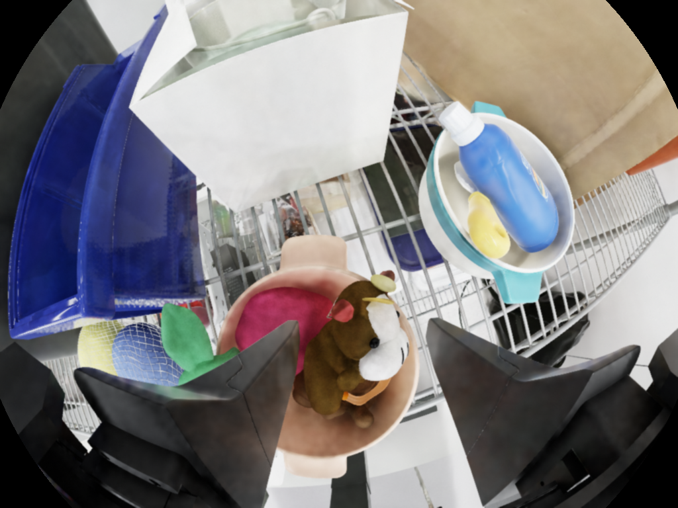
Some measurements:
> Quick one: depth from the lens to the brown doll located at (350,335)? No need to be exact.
0.10m
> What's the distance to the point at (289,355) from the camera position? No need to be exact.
0.08m
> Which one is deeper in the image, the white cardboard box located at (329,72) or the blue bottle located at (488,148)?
the blue bottle
